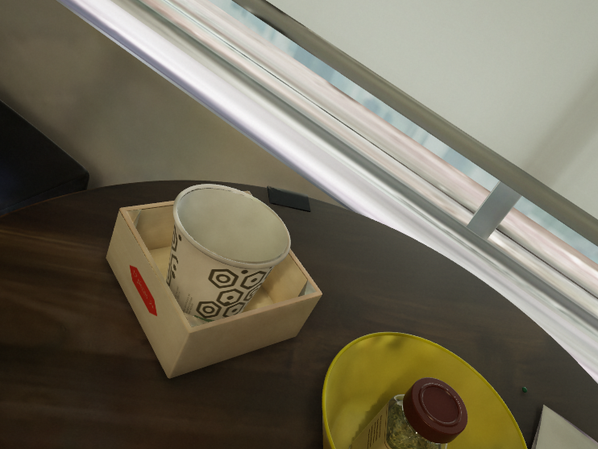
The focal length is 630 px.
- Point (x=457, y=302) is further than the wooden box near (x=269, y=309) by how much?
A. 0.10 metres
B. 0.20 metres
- B
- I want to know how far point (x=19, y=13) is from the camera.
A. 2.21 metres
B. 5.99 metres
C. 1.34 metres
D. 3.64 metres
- C
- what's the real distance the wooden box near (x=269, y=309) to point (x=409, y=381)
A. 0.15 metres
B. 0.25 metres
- A
